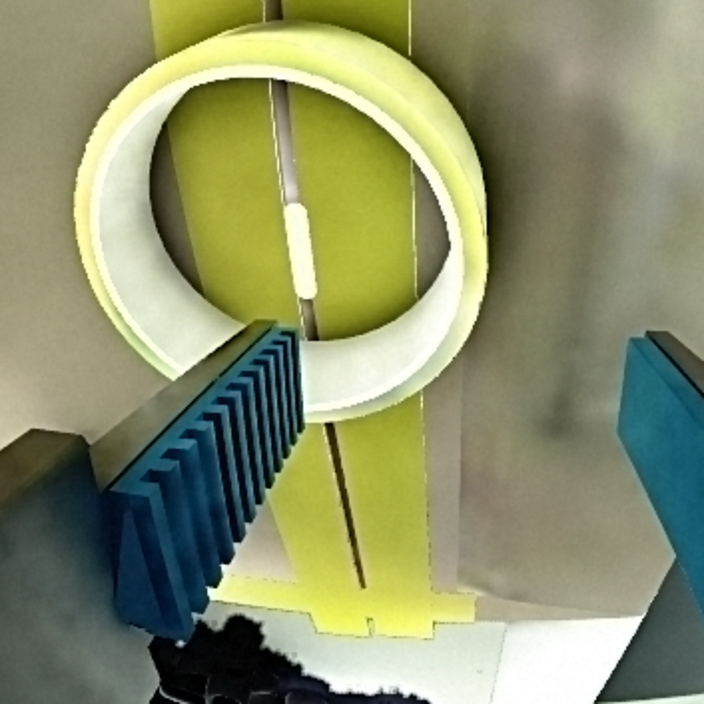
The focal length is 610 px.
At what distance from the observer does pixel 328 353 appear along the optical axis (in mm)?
153

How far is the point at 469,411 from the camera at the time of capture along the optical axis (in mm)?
166

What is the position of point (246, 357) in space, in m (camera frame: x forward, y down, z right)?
(0.076, 0.001, -0.013)

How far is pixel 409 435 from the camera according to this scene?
0.574 feet

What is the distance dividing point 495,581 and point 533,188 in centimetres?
16.0

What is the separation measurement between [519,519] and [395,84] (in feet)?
0.493

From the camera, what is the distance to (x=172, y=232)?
14.5cm

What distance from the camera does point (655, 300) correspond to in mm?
134

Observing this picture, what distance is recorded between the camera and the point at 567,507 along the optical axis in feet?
0.611

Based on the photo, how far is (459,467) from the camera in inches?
7.12

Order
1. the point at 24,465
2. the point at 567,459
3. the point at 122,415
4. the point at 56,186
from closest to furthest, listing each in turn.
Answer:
the point at 24,465
the point at 56,186
the point at 567,459
the point at 122,415

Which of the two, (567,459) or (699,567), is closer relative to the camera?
(699,567)

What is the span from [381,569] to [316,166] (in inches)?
6.22

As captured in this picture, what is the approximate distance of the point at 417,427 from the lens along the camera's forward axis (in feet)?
0.566

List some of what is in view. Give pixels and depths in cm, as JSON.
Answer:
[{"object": "yellow tape roll", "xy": [322, 56], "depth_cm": 9.1}]

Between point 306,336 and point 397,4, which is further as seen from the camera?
point 306,336

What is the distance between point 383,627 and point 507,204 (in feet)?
0.677

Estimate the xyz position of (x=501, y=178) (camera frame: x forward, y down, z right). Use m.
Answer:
(0.123, -0.037, 0.031)
